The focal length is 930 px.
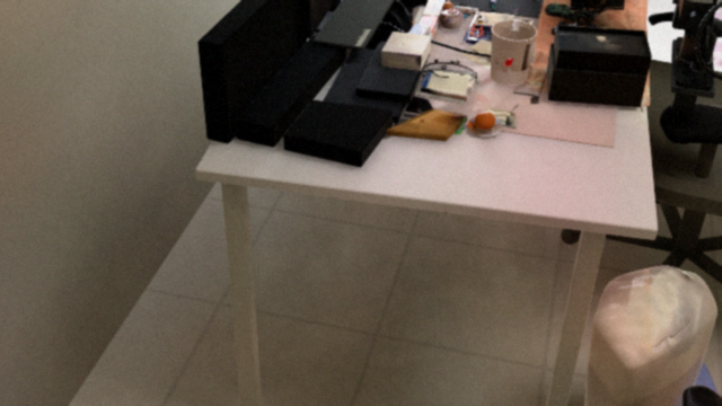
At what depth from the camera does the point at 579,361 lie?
7.171 feet

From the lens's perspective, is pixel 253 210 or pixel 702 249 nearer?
pixel 702 249

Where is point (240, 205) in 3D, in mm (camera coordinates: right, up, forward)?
(-211, -5, 1640)

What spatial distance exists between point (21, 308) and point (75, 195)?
0.855ft

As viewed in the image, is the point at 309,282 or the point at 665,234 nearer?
the point at 309,282

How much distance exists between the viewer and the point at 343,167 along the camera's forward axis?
5.195 ft

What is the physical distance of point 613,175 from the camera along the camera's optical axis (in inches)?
62.18

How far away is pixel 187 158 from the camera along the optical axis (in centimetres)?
248.5

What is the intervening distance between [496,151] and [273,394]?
81.6cm

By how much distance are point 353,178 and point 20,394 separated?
832mm

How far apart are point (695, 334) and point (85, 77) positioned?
50.82 inches

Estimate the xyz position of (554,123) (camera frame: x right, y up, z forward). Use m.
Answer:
(0.353, 0.145, 1.702)

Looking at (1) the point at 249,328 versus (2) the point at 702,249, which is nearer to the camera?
(1) the point at 249,328

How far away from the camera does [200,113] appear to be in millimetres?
2518

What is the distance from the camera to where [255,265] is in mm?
2437

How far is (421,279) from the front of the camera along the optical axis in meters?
2.406

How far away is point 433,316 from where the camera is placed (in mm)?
2297

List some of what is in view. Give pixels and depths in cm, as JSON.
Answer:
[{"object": "white box", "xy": [393, 56], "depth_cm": 177.8}, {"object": "long black bar", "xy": [311, 71], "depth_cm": 176.1}, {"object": "black box", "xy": [587, 90], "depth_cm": 173.4}, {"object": "flat black case", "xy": [387, 88], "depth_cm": 172.8}, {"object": "black rectangular block", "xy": [355, 144], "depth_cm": 157.9}]
